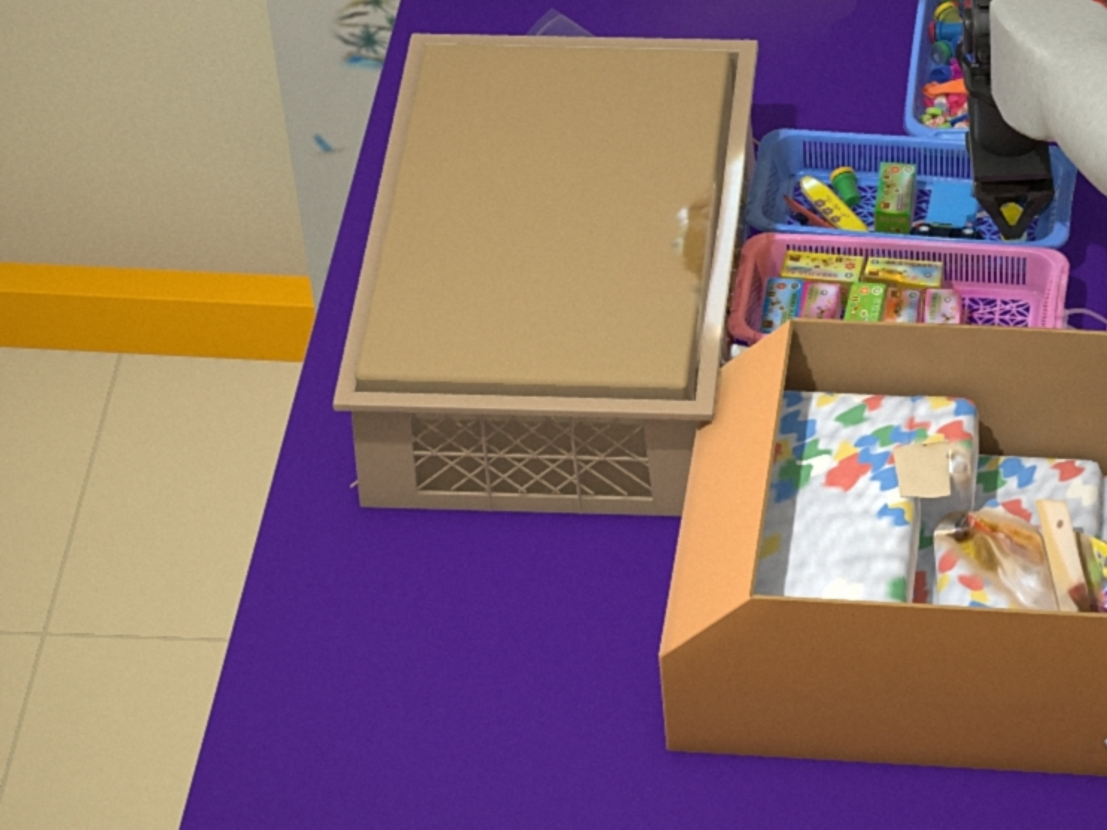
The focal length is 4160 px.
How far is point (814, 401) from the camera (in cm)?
331.6
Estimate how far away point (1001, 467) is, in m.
3.347
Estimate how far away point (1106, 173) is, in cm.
316.9
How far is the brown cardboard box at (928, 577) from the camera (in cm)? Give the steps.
Actual span ≈ 35.5 cm
Edge pixels: (918, 764), (943, 323)
Span in pixels = √((943 − 918)² + (764 − 323)²) = 442 px
Depth = focal length × actual span / span in pixels = 4160 × 35.5 / 442 = 334.1 cm
